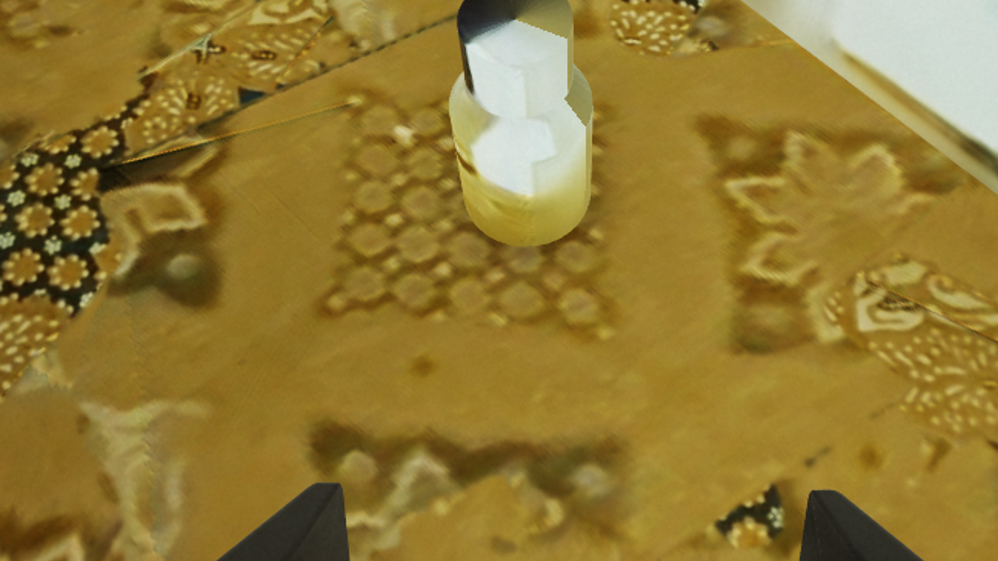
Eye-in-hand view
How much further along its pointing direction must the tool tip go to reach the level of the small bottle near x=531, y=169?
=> about 128 mm
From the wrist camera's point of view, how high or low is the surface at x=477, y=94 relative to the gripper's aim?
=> up by 6 mm
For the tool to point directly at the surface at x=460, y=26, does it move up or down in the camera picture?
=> up
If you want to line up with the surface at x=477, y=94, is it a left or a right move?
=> left
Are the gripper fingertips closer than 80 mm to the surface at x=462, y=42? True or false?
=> false
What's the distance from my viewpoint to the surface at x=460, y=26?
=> about 215 mm
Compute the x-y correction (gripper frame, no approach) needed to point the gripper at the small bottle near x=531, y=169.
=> left by 10 mm, down by 13 mm
